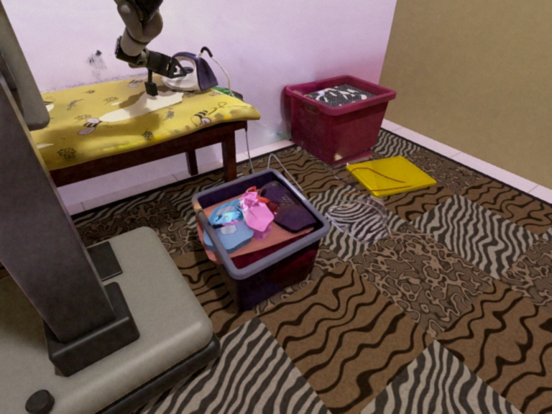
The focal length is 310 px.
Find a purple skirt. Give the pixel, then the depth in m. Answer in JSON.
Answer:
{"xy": [286, 208], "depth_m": 1.077}

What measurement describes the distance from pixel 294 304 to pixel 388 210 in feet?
2.26

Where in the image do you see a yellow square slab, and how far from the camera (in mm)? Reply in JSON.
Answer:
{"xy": [394, 165], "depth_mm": 1742}

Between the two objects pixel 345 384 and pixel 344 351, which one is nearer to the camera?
pixel 345 384

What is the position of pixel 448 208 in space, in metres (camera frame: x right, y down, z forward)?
(0.812, 0.008, 1.476)

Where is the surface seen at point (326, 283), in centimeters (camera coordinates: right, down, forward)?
(17.9, 27.0, 110.9)

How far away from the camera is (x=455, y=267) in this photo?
1188 mm

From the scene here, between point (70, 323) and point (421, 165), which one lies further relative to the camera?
point (421, 165)

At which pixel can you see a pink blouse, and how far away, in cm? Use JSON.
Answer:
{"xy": [254, 210], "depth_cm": 101.1}

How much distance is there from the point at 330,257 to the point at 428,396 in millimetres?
522

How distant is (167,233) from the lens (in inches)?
50.43

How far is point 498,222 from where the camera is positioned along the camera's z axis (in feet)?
4.62

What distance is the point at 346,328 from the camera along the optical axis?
97.5 cm

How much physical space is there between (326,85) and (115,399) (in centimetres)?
181.4

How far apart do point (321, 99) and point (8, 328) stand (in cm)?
162.3

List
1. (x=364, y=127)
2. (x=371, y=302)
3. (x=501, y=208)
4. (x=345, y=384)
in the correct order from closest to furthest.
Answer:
(x=345, y=384), (x=371, y=302), (x=501, y=208), (x=364, y=127)

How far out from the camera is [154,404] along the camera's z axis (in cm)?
79.3

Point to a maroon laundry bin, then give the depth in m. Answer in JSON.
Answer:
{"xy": [342, 126], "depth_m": 1.656}

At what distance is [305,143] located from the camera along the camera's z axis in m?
1.84

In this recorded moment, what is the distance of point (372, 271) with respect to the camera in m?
1.16

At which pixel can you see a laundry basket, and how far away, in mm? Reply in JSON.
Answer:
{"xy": [247, 289], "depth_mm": 929}

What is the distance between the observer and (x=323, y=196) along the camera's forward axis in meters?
1.52
